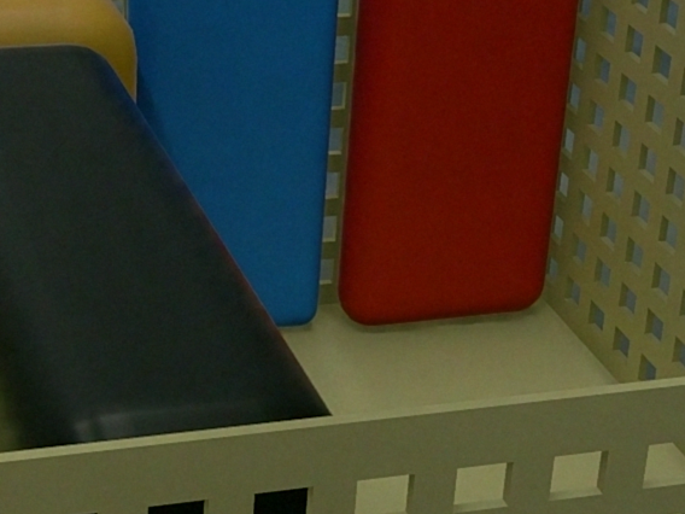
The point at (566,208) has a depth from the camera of 51.2 centimeters.
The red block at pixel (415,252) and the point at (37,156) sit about 16.6 centimeters from each other.
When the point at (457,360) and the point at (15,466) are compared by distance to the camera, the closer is the point at (15,466).
